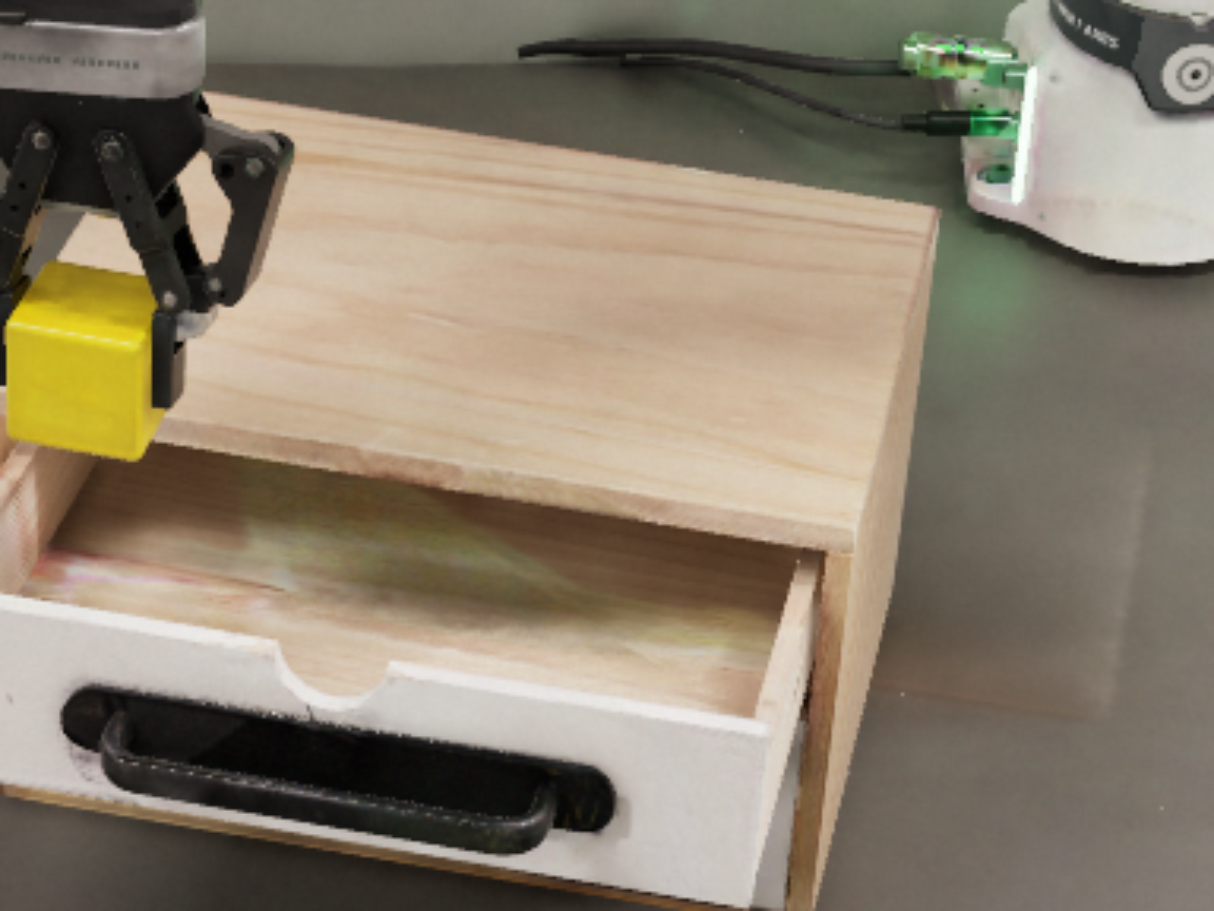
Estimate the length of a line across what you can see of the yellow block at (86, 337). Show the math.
True size ≈ 6.8 cm
Opposite edges: (86, 266), (86, 451)
Size in the image = 451 − 266 = 185 px
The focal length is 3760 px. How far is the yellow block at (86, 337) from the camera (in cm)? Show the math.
Depth = focal length × true size / size in the image = 3760 × 6.8 / 185 = 138.2 cm
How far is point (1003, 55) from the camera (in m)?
2.07
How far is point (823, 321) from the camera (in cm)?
156.7
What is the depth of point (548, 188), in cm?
163.2
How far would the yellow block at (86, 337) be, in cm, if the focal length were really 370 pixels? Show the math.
Depth = focal length × true size / size in the image = 370 × 6.8 / 185 = 13.6 cm
